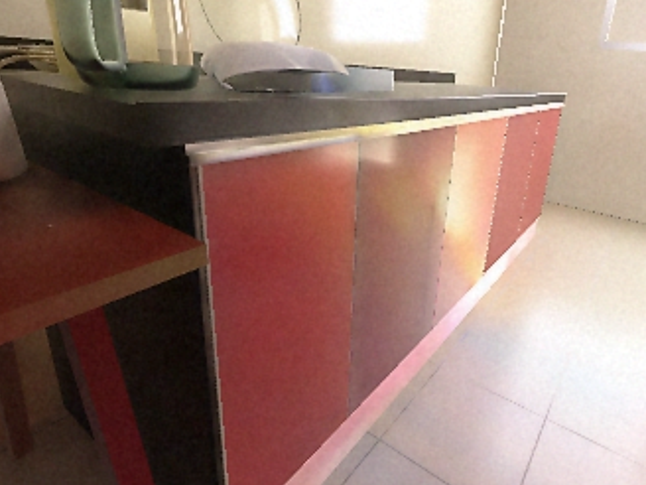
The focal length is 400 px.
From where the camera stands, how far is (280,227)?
554mm

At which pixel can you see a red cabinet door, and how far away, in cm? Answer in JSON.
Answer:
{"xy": [280, 223], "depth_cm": 55.2}

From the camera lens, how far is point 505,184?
128.4 cm

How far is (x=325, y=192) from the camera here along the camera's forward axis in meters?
0.598

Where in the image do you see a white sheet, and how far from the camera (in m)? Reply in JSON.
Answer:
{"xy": [280, 54], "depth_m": 0.595}

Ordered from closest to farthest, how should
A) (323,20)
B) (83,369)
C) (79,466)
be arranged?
(83,369) < (79,466) < (323,20)

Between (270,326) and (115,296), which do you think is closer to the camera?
(115,296)

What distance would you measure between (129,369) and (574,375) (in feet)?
3.596

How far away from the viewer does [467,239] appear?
3.729ft

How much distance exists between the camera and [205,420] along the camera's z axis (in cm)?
59.6

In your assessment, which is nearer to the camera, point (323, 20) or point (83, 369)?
point (83, 369)

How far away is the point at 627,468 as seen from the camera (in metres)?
0.819

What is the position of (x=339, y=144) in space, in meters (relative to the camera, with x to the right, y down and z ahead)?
(0.037, -0.154, 0.588)

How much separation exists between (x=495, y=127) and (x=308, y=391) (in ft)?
2.827

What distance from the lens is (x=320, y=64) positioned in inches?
23.22

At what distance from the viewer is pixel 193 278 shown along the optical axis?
50.4 cm

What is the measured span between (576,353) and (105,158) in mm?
1299

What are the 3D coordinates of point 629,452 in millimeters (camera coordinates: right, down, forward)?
(721, 478, 850)

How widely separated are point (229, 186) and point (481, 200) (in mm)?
896
